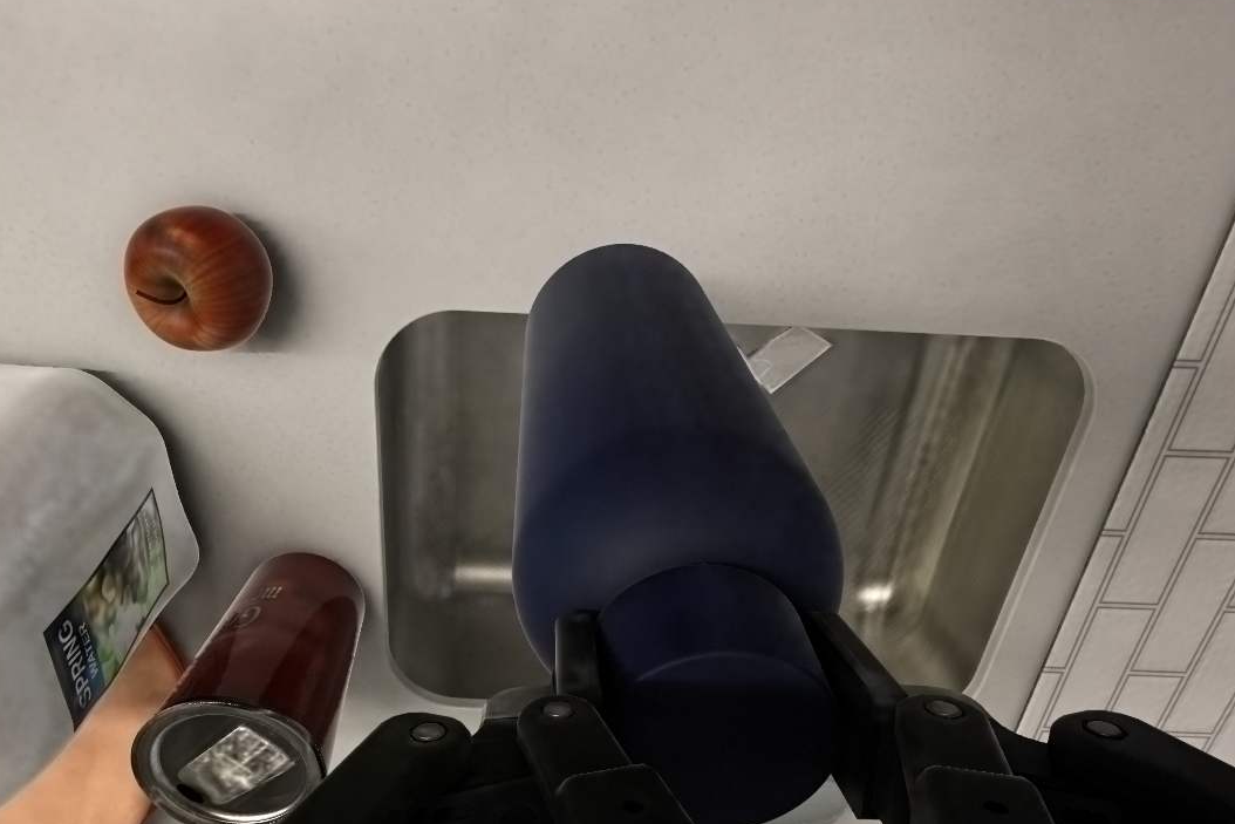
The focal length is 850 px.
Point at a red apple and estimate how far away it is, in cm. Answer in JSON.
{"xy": [177, 254], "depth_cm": 36.4}
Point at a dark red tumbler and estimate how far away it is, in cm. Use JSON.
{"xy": [305, 672], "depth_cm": 42.0}
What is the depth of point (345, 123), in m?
0.391
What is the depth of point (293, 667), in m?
0.416
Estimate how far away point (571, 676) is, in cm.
13.7
